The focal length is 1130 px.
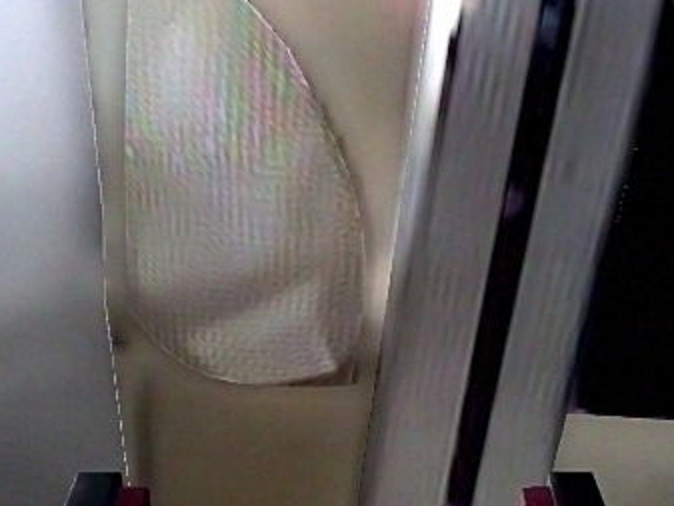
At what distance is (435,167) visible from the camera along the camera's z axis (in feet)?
1.30

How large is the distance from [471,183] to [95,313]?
15.5 centimetres

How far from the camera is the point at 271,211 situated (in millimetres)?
406

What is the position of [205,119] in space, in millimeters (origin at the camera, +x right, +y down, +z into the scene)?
(-45, -46, 388)

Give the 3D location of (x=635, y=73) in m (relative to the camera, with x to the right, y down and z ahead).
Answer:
(0.100, -0.060, 0.378)

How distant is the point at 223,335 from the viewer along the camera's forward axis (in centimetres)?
43.7

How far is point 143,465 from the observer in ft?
1.59

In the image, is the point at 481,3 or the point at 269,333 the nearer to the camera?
the point at 481,3

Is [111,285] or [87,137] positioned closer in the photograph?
[87,137]

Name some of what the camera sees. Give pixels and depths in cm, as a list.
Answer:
- beige scrap (243, 181): 39.9 cm

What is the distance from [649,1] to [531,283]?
0.11 m

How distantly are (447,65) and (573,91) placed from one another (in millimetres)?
44

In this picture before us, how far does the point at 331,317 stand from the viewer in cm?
43.5

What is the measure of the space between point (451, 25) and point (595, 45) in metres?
0.05

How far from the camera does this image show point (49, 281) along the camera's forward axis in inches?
16.99

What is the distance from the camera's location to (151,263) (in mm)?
422

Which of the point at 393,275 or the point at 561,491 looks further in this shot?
the point at 393,275

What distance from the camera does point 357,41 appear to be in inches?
14.95
